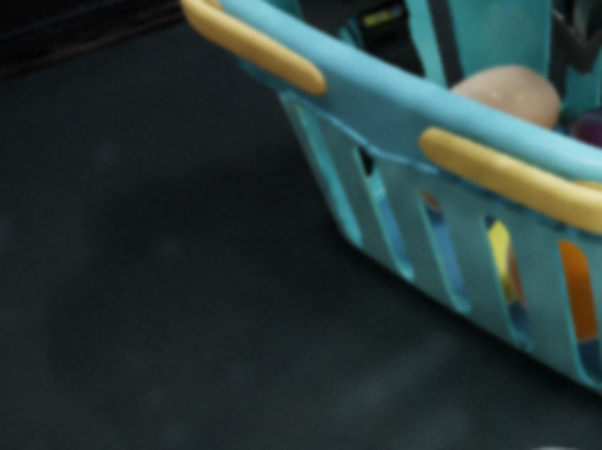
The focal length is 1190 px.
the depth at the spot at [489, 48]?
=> It's roughly 0.549 metres from the lens.
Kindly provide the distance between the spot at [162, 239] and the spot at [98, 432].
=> Around 0.112 metres, point to point.
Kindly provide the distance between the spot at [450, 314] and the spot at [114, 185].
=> Estimated: 0.191 metres.
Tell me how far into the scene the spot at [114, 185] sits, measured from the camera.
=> The spot at [114, 185] sits about 0.577 metres away.
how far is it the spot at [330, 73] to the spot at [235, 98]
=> approx 0.239 metres
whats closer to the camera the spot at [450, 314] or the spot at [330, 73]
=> That's the spot at [330, 73].
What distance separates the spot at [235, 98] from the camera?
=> 0.618 metres or so.
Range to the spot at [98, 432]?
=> The spot at [98, 432] sits about 0.453 metres away.
